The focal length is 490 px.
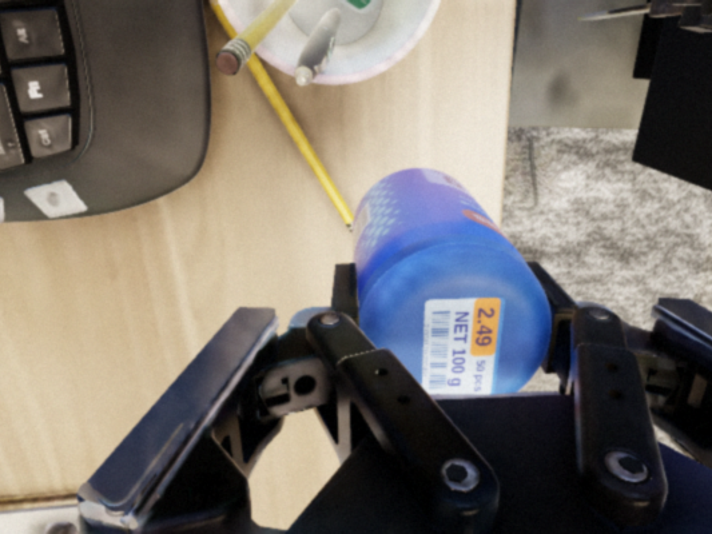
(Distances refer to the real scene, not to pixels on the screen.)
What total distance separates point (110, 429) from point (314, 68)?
0.35 meters

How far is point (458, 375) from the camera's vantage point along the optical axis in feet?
0.44

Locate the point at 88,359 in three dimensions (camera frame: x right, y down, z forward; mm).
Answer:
(-200, 70, 373)

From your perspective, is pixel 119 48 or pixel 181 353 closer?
pixel 119 48

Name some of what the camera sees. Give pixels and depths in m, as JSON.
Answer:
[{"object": "pen", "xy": [319, 56], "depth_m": 0.185}, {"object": "yellow pencil", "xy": [263, 79], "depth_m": 0.289}]

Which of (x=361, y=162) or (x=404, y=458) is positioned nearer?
(x=404, y=458)

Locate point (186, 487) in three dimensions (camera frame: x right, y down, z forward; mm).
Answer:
(-26, 34, 75)

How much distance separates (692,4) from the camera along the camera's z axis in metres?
0.29

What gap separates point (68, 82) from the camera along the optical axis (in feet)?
0.86

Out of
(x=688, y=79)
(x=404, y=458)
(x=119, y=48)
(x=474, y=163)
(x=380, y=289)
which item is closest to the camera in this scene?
(x=404, y=458)

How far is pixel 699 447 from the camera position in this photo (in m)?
0.11

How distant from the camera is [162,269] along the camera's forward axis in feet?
1.13

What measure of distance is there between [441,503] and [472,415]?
28mm

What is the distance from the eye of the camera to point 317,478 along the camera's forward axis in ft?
1.40

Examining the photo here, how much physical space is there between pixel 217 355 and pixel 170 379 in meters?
0.31

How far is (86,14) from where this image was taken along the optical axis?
10.05 inches

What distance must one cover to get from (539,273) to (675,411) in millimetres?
53

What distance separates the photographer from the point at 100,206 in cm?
29.7
